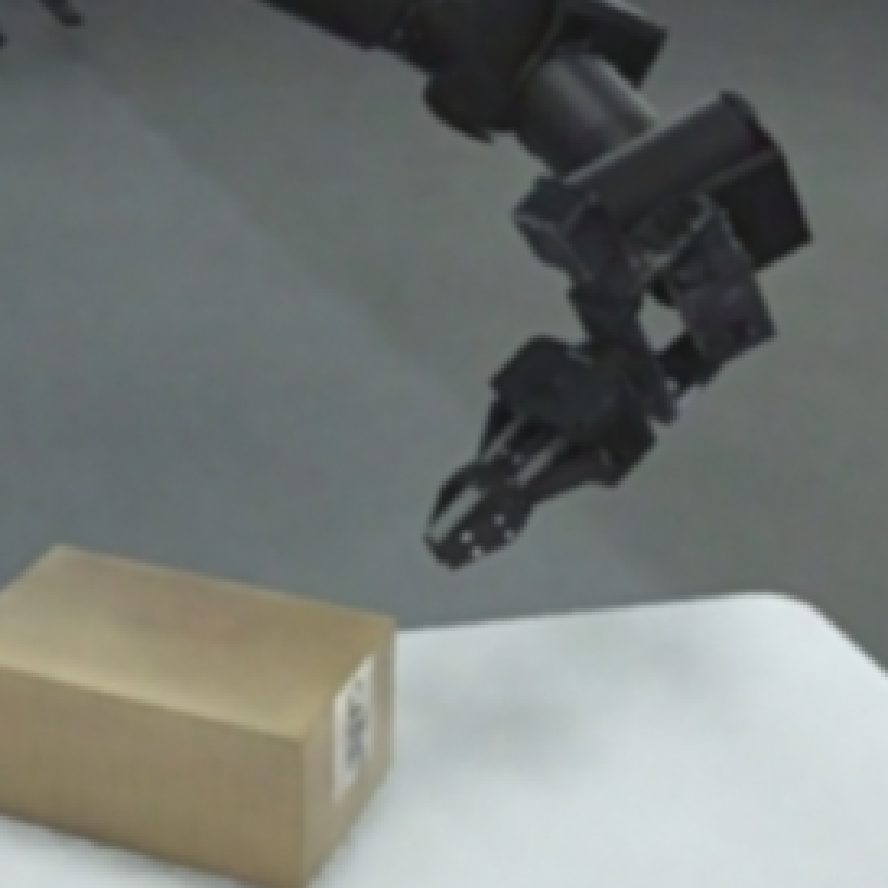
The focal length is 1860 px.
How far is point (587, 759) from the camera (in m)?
1.130
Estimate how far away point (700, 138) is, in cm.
110.3
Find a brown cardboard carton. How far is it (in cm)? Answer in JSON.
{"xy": [177, 704], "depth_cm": 97.2}
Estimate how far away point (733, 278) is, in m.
1.051
